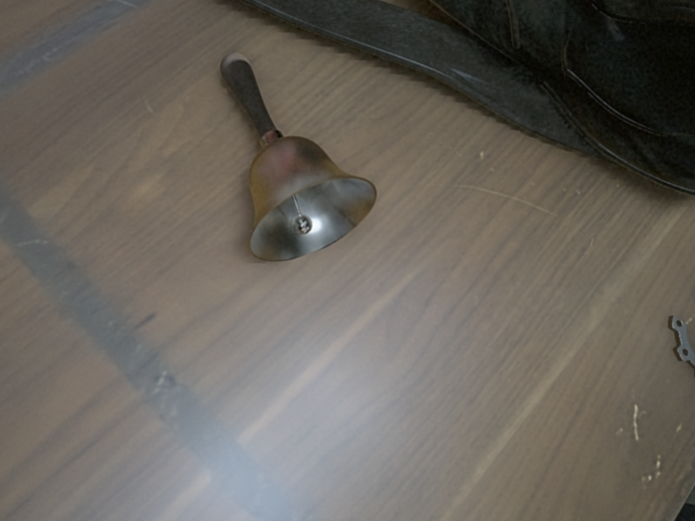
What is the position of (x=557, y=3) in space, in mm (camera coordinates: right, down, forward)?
(119, -146, 304)

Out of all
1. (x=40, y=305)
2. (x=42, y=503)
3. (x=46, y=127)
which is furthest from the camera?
(x=46, y=127)

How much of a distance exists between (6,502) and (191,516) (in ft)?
0.28

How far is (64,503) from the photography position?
25.4 centimetres

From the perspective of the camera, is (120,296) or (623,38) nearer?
(120,296)

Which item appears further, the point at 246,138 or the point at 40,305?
the point at 246,138

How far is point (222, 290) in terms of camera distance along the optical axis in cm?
29.8

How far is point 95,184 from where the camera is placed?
11.66 inches

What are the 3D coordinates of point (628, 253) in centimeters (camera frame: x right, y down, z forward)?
(19.2, -0.5, 37.0)

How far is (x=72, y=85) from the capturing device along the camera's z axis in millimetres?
307

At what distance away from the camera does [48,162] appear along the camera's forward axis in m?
0.29

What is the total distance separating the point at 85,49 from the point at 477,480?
13.46 inches

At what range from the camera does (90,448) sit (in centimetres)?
26.3

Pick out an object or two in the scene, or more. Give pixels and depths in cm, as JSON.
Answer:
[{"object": "metal hand bell", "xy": [304, 221], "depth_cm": 30.1}]

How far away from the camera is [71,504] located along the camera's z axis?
0.835 feet

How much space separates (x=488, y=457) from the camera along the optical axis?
310 millimetres

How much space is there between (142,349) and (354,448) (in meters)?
0.13

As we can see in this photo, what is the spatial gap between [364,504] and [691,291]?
0.878 ft
